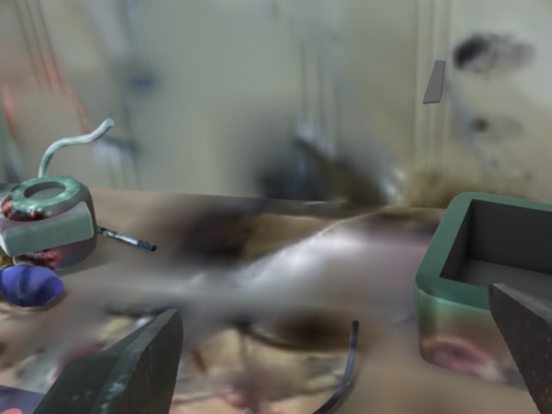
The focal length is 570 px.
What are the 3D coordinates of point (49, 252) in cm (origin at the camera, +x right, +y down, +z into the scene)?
(-18.4, 3.7, 46.2)

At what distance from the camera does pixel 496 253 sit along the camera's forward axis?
0.434 meters

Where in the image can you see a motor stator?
(53, 213)

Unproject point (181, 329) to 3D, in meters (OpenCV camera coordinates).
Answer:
(-0.022, 0.029, 0.135)

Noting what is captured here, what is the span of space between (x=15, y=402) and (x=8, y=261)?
0.557 feet

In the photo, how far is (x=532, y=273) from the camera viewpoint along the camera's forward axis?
0.424 m

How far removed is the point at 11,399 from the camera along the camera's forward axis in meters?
0.359

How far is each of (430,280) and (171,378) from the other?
24.7cm

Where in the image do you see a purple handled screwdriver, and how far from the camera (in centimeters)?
[30,278], 43.3 centimeters

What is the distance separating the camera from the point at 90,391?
0.301 ft

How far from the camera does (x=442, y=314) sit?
1.083 feet

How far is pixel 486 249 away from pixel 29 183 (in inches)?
14.87

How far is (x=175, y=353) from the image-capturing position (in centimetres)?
12.6

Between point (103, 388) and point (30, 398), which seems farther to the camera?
point (30, 398)

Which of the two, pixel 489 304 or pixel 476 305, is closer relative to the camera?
pixel 489 304

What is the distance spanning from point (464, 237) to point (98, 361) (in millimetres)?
362

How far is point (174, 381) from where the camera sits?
0.399ft

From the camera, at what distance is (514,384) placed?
1.112 feet

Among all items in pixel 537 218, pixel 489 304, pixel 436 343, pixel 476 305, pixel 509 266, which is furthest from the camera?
pixel 509 266
